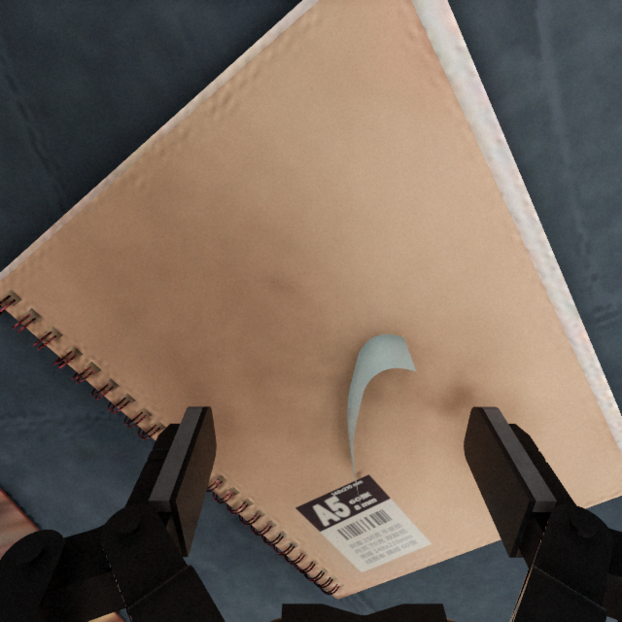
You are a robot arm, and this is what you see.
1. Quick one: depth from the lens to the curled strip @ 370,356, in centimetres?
Somewhere near 12.7 cm.
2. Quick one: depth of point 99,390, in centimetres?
14.5 cm.
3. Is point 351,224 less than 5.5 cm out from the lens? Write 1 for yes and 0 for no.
0
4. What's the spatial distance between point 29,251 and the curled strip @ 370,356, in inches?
roughly 4.3 in
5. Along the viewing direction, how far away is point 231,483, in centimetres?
Around 16.7 cm.
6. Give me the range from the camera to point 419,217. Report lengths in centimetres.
Its depth is about 11.7 cm.
